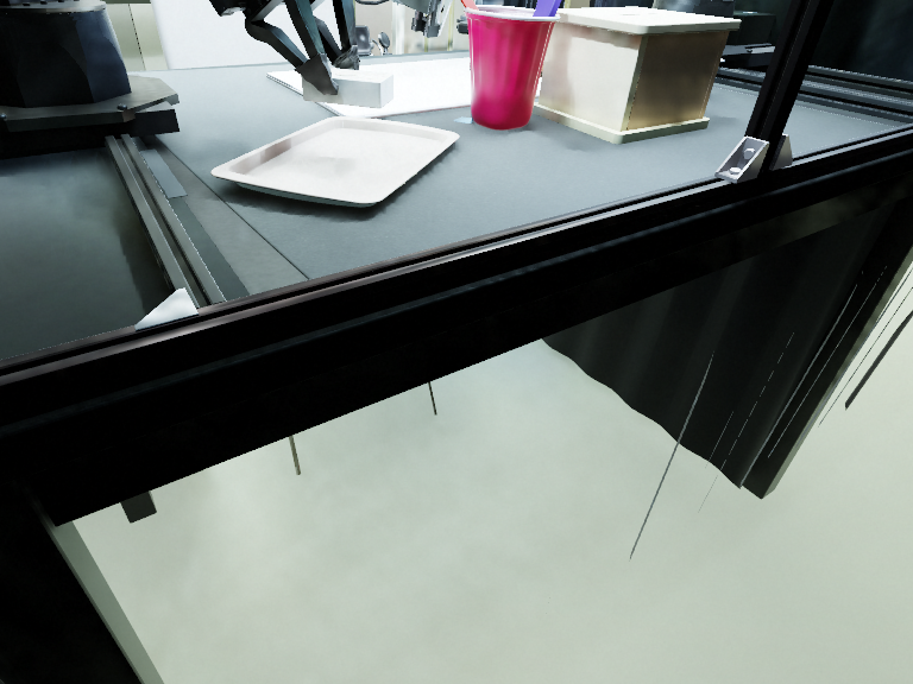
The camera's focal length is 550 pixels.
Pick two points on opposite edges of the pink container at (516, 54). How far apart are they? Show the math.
Real size: about 13.9 cm
Edge pixels: (501, 130), (512, 7)
Size in the image = sqrt((512 - 501)^2 + (130 - 7)^2) = 123 px
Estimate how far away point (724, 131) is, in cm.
63.3
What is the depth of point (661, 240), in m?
0.413
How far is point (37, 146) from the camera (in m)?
0.468
